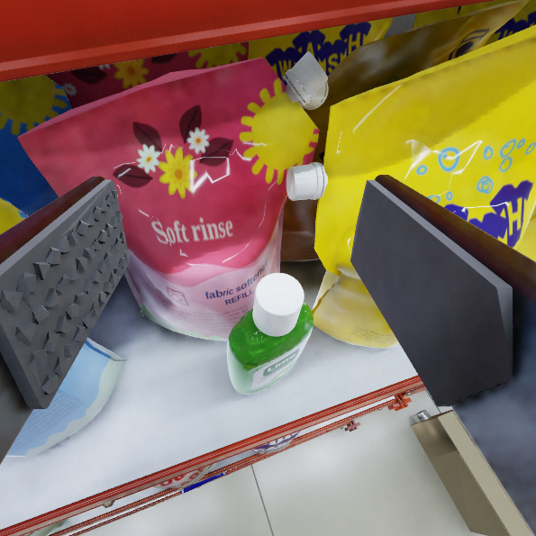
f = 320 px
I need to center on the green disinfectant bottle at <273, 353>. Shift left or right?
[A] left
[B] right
[B] right
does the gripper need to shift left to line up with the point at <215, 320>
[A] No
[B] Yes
[B] Yes
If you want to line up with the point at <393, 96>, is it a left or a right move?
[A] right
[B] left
[A] right
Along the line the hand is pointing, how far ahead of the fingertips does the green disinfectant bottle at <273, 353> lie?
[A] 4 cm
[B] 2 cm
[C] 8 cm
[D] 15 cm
[C] 8 cm
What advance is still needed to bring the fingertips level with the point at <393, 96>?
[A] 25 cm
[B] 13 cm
[B] 13 cm
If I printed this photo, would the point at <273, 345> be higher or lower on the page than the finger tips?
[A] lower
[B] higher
[A] lower
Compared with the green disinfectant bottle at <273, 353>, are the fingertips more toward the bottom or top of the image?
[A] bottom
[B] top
[B] top
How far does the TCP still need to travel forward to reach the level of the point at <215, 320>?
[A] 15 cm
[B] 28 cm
[A] 15 cm
